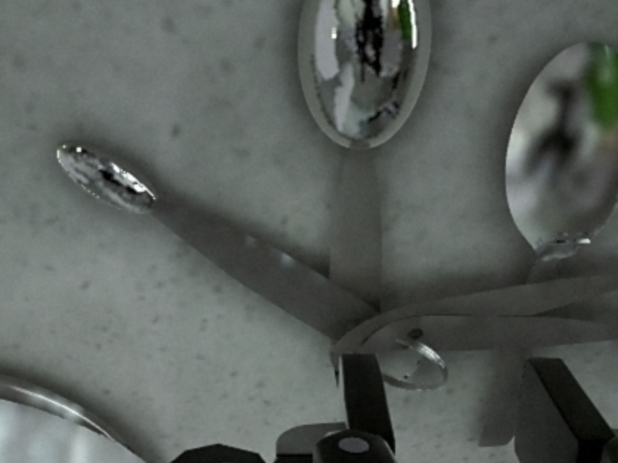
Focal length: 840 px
Range to the metal spoon at column 574, row 102?
~20.1 cm.
Estimate the distance between the camera and point column 16, row 404.
~27.3 cm.
depth check: point column 357, row 167 beyond point column 373, row 30?
Yes.
Please report the distance between the lens and point column 571, row 195.
~20.9 cm.
Depth of point column 367, row 22 from the viewer?
~18.4 cm.
Estimate the true distance between the metal spoon at column 574, row 102 and point column 373, row 30.
~5.2 cm.
Calculate the distance from point column 571, row 195 to point column 584, row 230.
~1.3 cm.
